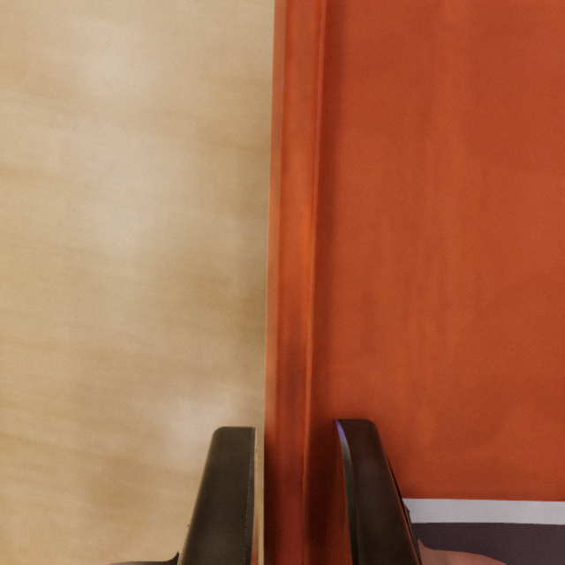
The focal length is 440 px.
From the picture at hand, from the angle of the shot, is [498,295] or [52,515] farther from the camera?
[52,515]

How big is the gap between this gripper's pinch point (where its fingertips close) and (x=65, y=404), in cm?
13.4

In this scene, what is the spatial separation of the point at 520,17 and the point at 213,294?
12.6cm

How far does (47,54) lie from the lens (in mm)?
155

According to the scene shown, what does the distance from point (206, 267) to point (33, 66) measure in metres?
0.093

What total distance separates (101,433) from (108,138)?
11.2 cm

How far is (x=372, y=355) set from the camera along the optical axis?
0.068 metres

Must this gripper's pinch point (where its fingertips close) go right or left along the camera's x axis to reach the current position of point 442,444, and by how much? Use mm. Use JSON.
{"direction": "right", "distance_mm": 24}

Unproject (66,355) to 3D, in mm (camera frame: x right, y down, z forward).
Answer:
(-83, 28, 169)

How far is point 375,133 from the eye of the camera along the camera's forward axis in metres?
0.064

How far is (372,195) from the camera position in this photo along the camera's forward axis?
0.065m

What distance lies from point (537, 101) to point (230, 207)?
0.112 metres

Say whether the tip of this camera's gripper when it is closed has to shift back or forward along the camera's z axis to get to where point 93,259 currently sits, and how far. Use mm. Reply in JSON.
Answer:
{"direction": "forward", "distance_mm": 94}

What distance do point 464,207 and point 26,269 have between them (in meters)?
0.159

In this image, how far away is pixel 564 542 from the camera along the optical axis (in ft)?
0.230

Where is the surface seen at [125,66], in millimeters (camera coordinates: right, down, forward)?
(-55, -76, 155)

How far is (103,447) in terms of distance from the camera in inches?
6.84

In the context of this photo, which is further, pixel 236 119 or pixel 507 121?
pixel 236 119

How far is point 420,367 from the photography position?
68 millimetres

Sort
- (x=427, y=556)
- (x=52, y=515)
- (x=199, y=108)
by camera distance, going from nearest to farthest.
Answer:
1. (x=427, y=556)
2. (x=199, y=108)
3. (x=52, y=515)

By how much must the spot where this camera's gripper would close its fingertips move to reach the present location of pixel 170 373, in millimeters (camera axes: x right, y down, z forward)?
(-44, 2, 99)

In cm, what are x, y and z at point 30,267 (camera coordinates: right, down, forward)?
(-9.4, -0.5, 16.5)

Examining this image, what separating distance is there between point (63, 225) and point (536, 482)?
0.530ft

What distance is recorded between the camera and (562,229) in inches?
2.58

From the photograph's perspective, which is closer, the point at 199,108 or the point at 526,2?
the point at 526,2

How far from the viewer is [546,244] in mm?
66

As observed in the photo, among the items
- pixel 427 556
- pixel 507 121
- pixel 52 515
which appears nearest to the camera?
pixel 427 556
